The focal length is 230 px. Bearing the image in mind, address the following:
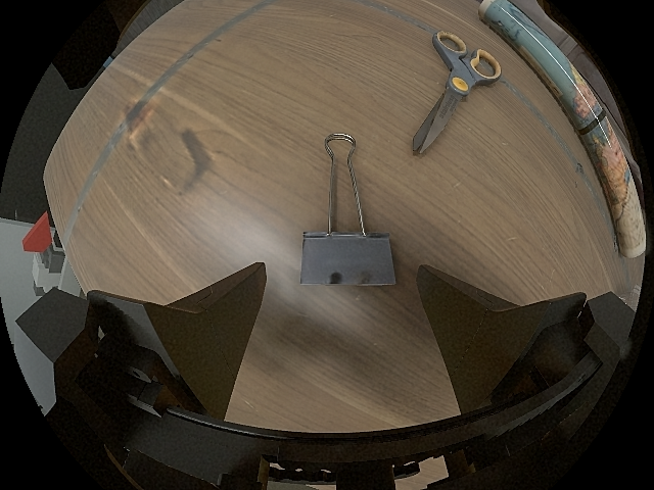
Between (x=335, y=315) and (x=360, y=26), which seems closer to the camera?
(x=335, y=315)

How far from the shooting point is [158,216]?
142 millimetres

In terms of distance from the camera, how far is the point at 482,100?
153 millimetres

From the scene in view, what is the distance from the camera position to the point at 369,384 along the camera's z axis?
0.442 feet

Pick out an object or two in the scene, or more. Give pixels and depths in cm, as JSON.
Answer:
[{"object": "scissors", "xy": [456, 91], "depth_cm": 14.1}, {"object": "binder clip", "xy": [340, 268], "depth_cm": 12.0}]

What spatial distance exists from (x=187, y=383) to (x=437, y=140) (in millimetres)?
199

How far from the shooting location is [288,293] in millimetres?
139

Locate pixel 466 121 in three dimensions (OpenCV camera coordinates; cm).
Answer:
(12.0, -10.6, 15.1)

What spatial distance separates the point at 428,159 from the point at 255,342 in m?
0.175

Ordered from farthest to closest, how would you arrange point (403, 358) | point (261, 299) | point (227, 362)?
point (403, 358), point (261, 299), point (227, 362)

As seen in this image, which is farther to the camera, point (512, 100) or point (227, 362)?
point (512, 100)

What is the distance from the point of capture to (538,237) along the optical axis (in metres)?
0.144

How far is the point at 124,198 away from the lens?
5.63 inches

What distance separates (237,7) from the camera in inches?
6.45

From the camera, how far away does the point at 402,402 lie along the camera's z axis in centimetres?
13.3

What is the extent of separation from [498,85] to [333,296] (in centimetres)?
28.0

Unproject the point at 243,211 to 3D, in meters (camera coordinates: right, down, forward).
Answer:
(-0.055, -0.022, 0.143)

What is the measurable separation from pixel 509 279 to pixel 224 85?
0.290 m
